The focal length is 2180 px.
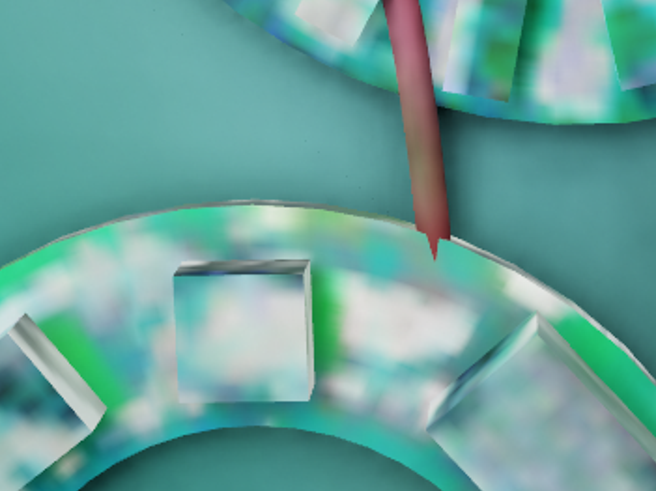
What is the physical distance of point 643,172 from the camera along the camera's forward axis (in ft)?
0.399

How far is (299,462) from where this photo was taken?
127mm

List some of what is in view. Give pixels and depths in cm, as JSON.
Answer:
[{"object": "green ring board", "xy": [139, 333], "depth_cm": 12.4}]

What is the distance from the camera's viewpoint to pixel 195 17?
122mm

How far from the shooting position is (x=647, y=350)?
12.4cm

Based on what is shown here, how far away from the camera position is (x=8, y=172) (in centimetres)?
12.5

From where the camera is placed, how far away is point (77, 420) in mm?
121

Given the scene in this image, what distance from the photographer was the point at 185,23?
4.81 inches

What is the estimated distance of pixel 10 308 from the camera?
0.124 meters
